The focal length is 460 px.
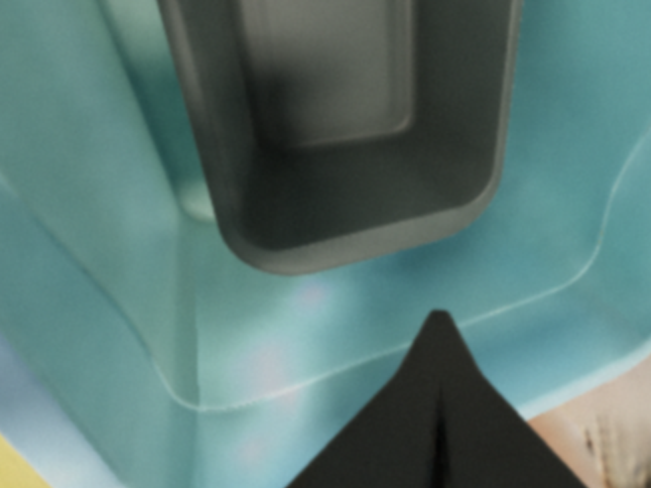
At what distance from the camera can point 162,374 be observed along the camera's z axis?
0.178m

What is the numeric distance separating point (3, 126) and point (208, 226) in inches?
6.57

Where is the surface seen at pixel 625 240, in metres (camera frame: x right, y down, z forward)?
(0.136, -0.001, 0.181)

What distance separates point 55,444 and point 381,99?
185 millimetres

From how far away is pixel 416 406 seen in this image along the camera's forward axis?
0.069m

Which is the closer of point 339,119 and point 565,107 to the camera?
point 565,107

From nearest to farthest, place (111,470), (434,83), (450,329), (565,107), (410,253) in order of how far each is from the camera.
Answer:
1. (450,329)
2. (111,470)
3. (565,107)
4. (434,83)
5. (410,253)

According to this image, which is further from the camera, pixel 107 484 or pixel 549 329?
pixel 549 329

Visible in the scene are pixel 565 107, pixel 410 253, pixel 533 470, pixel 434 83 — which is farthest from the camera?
pixel 410 253

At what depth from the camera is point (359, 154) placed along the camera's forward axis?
0.790 feet

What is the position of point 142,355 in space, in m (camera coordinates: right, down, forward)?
(-0.052, 0.033, 0.166)

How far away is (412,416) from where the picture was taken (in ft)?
0.219

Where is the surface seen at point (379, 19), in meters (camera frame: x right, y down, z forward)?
(0.027, -0.107, 0.212)

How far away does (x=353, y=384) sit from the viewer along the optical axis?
19.6cm

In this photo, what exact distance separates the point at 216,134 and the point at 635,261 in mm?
179

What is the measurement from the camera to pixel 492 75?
0.186 m

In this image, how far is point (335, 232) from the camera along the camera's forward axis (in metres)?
0.209

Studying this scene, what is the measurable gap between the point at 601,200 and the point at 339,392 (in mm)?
143

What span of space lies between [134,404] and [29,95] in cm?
8.4

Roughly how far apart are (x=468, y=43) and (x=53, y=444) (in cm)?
19.1

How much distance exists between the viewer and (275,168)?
0.233 metres

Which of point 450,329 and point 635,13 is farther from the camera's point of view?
point 635,13

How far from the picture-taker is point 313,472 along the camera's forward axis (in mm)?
58
